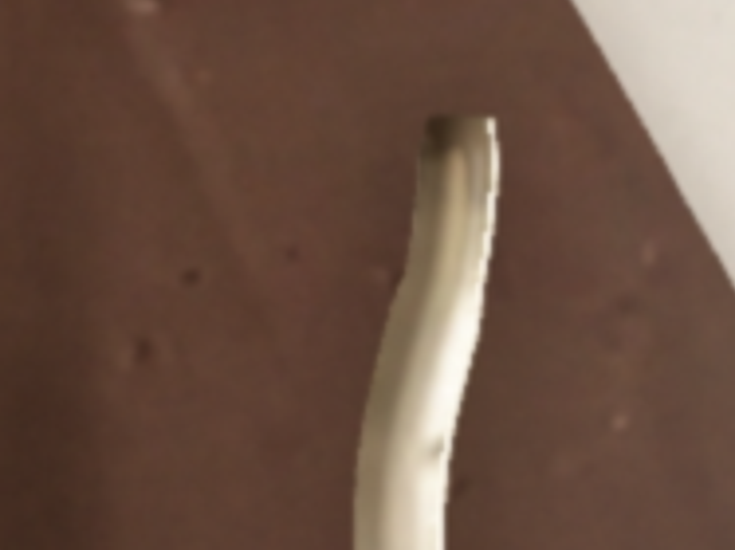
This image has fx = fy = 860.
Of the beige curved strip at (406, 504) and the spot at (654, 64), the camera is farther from the spot at (654, 64).
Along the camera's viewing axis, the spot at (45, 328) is 12.1 centimeters out.
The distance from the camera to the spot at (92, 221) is 11.9 centimeters.
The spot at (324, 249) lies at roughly 11.6 centimeters from the camera.
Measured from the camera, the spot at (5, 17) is 11.8 centimeters away.
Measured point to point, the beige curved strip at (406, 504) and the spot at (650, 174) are 5.6 centimeters apart.
